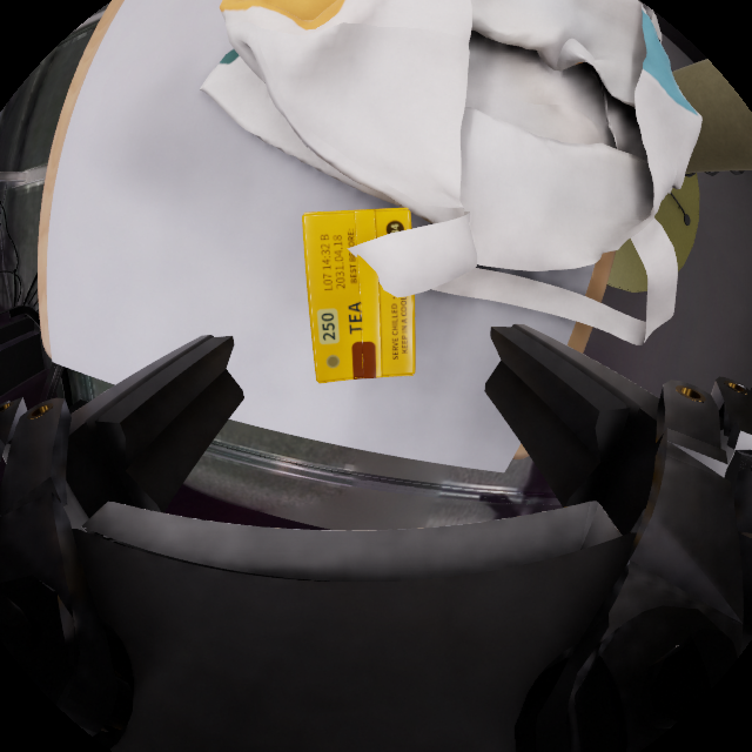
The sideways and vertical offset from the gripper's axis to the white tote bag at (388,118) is 0.011 m to the right and 0.102 m up.
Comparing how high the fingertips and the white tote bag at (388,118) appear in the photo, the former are lower.
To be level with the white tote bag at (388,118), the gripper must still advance 0.051 m.
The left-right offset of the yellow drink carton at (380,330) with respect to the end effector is 0.006 m to the right.
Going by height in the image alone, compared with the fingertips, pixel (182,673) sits lower.
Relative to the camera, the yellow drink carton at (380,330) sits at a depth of 0.116 m.
